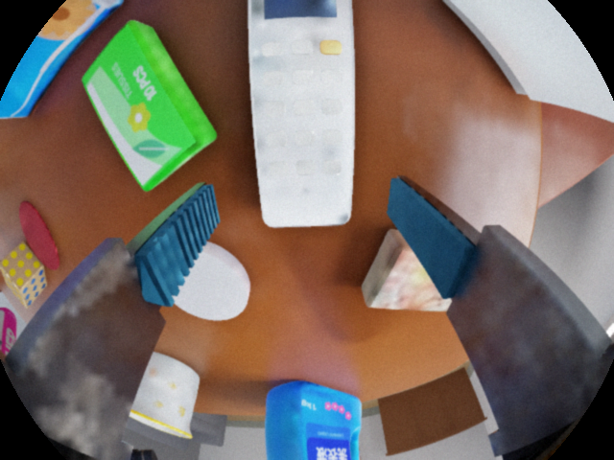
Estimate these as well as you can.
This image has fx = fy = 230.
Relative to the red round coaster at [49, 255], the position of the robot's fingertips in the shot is higher.
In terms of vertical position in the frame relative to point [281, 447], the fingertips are further up.
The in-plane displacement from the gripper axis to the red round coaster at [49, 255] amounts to 0.289 metres to the left and 0.062 metres down.
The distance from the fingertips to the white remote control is 0.027 metres.
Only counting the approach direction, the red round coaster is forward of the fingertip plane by 0.033 metres.
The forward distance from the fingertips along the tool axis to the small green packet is 0.014 metres.
